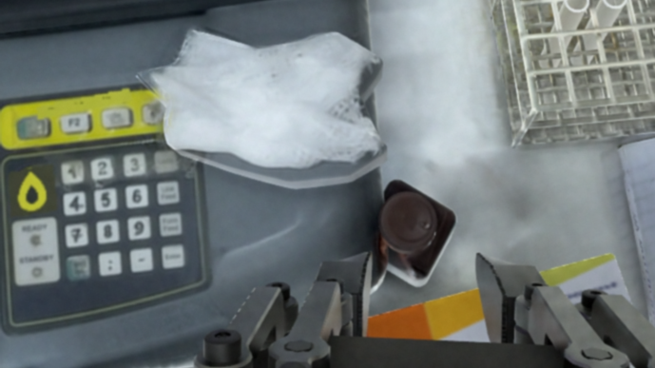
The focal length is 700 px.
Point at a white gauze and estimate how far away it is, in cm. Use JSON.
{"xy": [312, 128], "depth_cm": 29.1}
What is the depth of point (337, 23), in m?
0.329
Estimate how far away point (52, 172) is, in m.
0.331
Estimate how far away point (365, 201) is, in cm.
32.4
